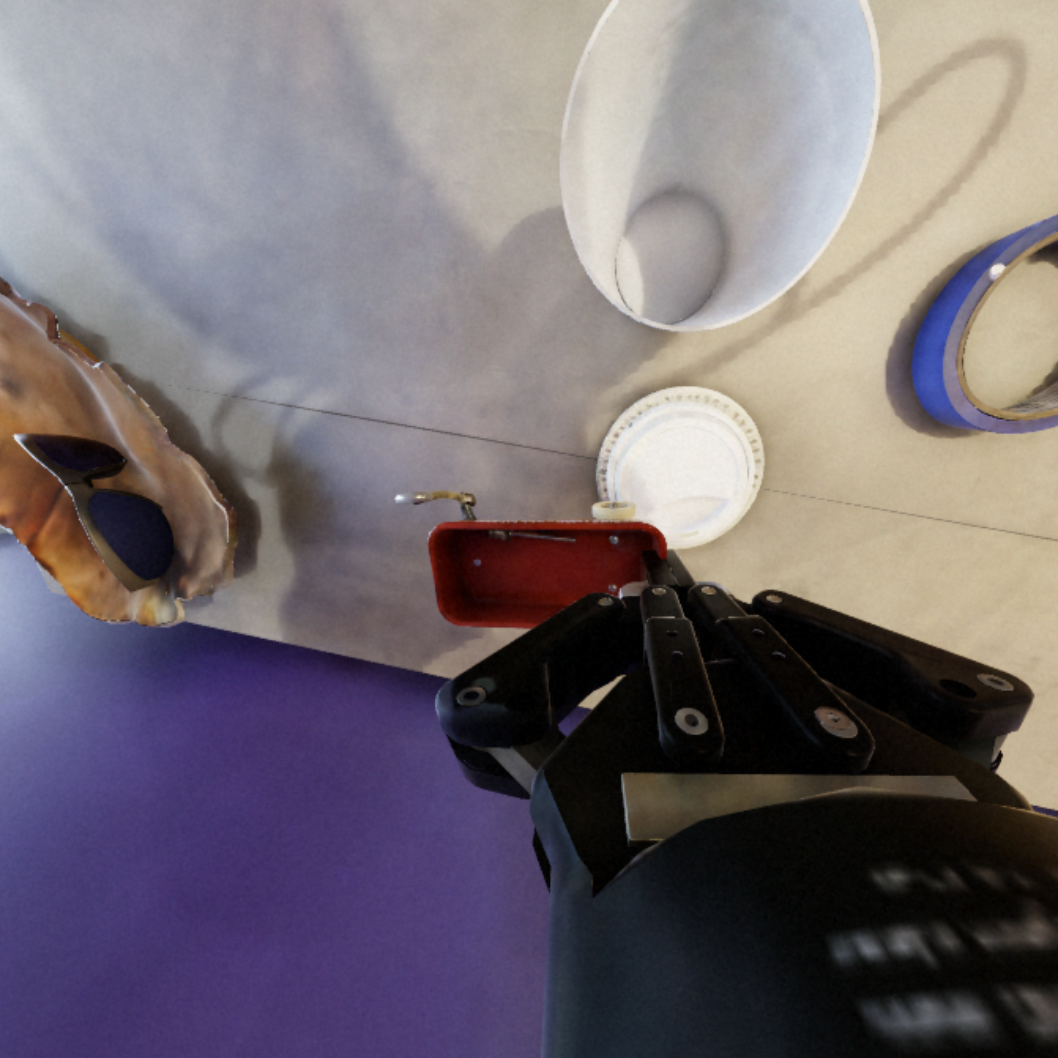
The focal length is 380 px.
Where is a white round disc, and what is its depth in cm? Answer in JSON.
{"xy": [707, 396], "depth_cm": 22.4}
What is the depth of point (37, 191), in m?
0.235
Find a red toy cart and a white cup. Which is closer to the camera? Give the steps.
Red toy cart: at (541, 568), depth ≈ 18.1 cm
White cup: at (700, 130), depth ≈ 15.4 cm
Depths: 15.4 < 18.1
Answer: white cup
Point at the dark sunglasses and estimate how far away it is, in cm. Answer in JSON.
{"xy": [120, 541], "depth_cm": 26.7}
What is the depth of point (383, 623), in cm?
33.9
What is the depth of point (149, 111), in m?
0.211
